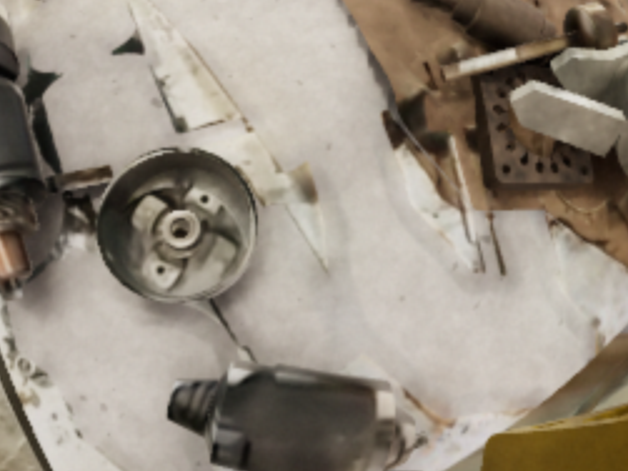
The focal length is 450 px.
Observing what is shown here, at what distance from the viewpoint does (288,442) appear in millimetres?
155

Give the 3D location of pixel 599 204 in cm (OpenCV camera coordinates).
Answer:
(17.6, -1.3, 23.9)

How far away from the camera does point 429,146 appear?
0.228m

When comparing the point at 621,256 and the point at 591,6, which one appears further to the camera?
the point at 621,256

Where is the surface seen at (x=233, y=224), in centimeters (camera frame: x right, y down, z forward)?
(-3.8, -0.5, 21.0)

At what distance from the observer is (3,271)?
155mm

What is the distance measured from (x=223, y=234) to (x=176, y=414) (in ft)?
0.282

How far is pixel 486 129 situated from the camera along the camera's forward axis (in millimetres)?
221

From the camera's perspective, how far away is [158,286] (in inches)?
7.92

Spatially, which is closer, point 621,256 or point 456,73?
point 456,73

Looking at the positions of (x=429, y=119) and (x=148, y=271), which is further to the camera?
(x=429, y=119)

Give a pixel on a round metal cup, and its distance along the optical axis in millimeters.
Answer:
[198, 216], 208 millimeters

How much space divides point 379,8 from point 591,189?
0.167m

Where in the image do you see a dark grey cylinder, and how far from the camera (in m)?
(301, 424), 0.157 m

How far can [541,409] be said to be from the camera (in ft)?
1.026

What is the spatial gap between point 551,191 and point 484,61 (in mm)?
84

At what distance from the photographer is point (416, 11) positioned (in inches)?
9.39

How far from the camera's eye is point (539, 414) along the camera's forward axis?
31.0cm

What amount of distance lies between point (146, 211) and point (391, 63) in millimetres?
148
